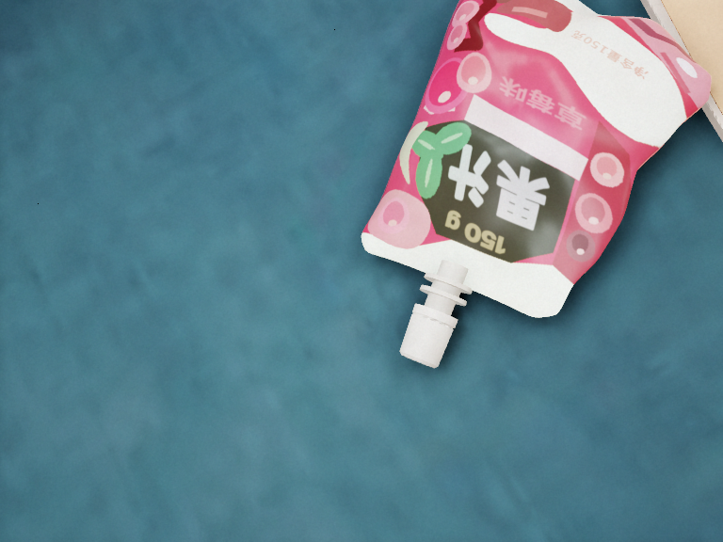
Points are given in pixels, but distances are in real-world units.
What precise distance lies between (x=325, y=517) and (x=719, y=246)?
16.4cm

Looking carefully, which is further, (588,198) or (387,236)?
(387,236)

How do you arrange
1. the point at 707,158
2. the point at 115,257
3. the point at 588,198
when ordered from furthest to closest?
the point at 115,257 → the point at 707,158 → the point at 588,198

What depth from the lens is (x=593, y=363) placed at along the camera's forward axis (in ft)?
1.102

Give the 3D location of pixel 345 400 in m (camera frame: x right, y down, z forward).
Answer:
(-0.005, 0.046, 0.348)

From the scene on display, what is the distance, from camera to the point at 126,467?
35.7 cm

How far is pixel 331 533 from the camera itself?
33.9cm

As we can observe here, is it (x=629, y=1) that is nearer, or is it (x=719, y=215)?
(x=719, y=215)

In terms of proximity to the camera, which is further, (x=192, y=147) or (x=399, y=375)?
(x=192, y=147)

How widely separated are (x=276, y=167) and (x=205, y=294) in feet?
0.180

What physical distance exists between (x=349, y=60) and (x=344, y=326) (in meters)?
0.102

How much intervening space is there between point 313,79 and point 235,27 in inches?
1.56

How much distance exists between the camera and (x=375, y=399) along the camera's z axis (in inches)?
13.63

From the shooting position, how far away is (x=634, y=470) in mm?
326

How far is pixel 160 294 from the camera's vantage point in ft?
1.210

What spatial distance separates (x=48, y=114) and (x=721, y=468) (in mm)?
283

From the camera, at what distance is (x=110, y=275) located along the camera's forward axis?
374 mm

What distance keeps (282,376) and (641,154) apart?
0.476ft

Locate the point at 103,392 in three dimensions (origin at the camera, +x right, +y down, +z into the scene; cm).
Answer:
(-9.5, 4.5, 36.4)

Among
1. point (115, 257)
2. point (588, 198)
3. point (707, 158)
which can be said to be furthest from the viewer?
point (115, 257)

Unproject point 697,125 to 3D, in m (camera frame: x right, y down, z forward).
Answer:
(0.118, -0.051, 0.347)

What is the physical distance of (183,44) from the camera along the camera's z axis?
39.0 cm

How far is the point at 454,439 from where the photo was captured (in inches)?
13.32
